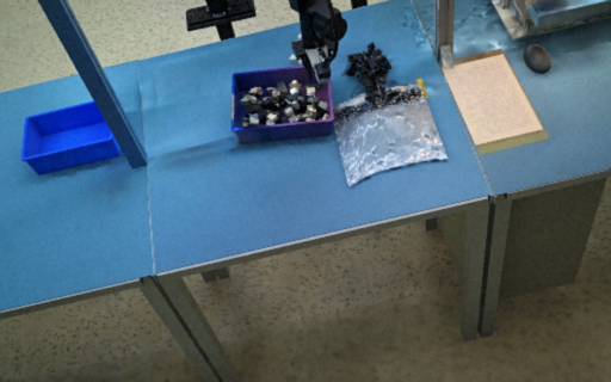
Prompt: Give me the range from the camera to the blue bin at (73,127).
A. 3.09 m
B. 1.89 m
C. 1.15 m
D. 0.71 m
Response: B

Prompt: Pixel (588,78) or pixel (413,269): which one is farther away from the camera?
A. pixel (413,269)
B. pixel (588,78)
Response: A

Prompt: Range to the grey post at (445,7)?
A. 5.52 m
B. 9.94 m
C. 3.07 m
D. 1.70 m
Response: D

